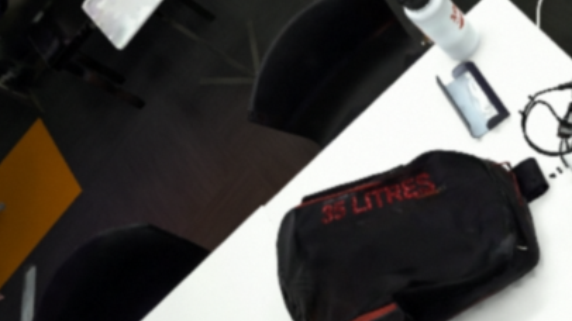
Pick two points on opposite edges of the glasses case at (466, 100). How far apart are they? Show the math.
Physical size ≈ 9.7 cm
Edge pixels: (453, 109), (490, 85)
Size in pixels = √((490 − 453)² + (109 − 85)²) = 44 px
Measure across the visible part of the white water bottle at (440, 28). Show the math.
Physical size ≈ 8.7 cm
Edge pixels: (430, 39), (459, 10)
Size in pixels = √((459 − 430)² + (39 − 10)²) = 41 px
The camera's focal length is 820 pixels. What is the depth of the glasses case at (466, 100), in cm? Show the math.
Depth = focal length × physical size / size in pixels = 820 × 9.7 / 44 = 180.8 cm
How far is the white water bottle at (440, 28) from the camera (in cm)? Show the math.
Depth = focal length × physical size / size in pixels = 820 × 8.7 / 41 = 174.0 cm
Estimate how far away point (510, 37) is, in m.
1.824
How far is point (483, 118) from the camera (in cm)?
176.7
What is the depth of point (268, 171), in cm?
302.4
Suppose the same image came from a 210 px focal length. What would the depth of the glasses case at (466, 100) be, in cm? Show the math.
Depth = focal length × physical size / size in pixels = 210 × 9.7 / 44 = 46.3 cm
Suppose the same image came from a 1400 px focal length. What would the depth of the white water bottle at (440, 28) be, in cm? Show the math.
Depth = focal length × physical size / size in pixels = 1400 × 8.7 / 41 = 297.1 cm
